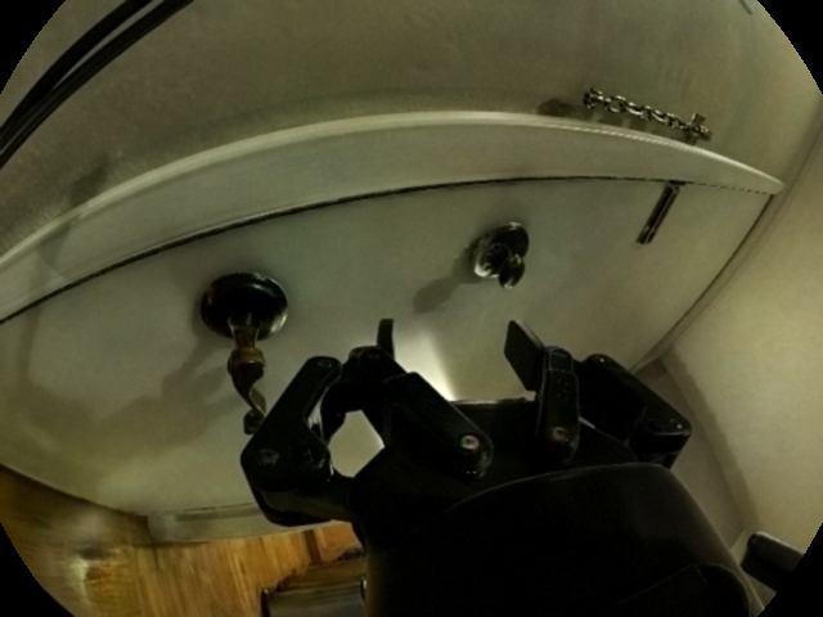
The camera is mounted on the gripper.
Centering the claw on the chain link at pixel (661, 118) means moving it 17.2 centimeters right and 15.2 centimeters up.
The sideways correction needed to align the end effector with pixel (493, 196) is 3.7 centimeters right.
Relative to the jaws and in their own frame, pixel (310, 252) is 8.4 centimeters left, 3.7 centimeters up and 4.1 centimeters forward.
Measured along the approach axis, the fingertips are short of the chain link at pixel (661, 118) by 3.8 centimeters.
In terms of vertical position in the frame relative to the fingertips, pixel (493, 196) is further up.
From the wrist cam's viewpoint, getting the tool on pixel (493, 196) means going up.
